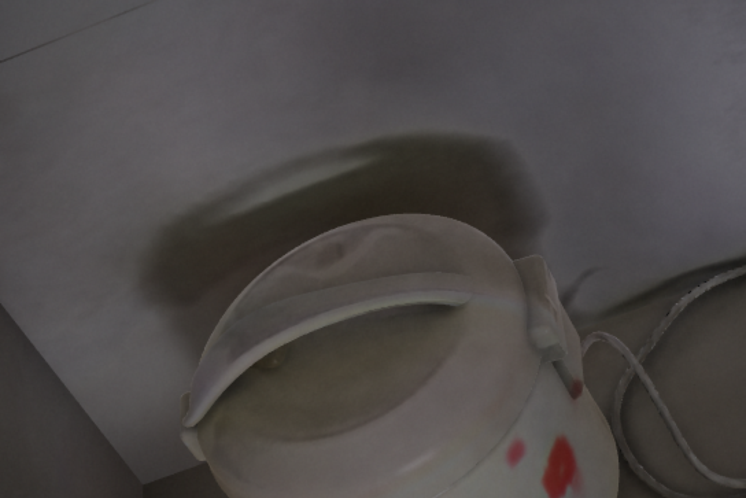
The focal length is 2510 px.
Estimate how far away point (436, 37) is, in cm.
159.5
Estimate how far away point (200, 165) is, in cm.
165.1
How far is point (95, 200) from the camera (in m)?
1.66
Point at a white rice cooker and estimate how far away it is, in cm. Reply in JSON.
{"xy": [355, 413], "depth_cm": 150.9}
